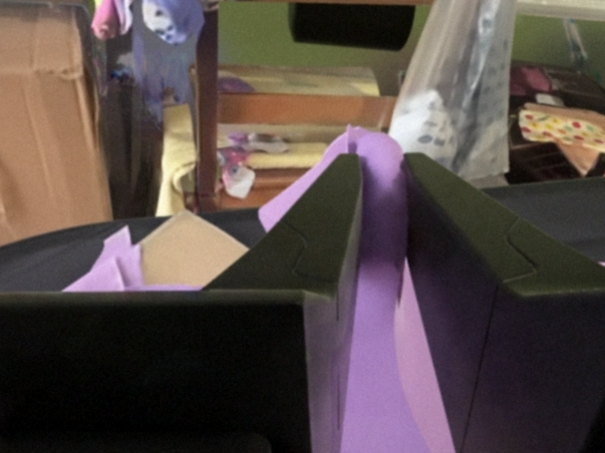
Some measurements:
How far away does the surface at (348, 137) sit from the point where this was shot?
Answer:
0.12m.
Along the camera's viewing axis, how much farther is the surface at (291, 192) than the surface at (88, 378)?
Answer:
0.11m.
How far is it from the surface at (499, 402) over to the surface at (291, 192)?
Answer:
0.10m.
Checking: how far is the surface at (348, 137) from the surface at (479, 242)?
Answer:
0.06m.
Say the depth of the surface at (479, 242).
Answer:
0.07m.
What's the straight distance from the surface at (88, 378) over to the surface at (467, 238)?
Answer:
0.05m.
Where along the depth axis is the surface at (467, 238), counting from the camera?
Answer:
0.07m.
